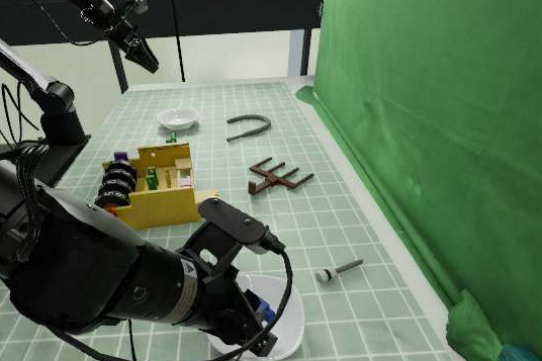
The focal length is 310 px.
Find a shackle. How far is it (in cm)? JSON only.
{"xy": [267, 125], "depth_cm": 89.1}
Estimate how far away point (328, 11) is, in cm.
91.6
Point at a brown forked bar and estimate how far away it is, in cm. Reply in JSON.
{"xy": [252, 187], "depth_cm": 62.6}
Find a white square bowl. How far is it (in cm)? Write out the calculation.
Pixel: (178, 121)
Edge pixels: (159, 122), (199, 116)
Size in pixels = sqrt((199 - 159)**2 + (122 - 116)**2) = 40 px
Physical size ~ 12.3 cm
Depth = focal length * physical size / size in pixels = 310 * 12.3 / 40 = 95.3 cm
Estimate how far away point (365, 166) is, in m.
0.695
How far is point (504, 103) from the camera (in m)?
0.352
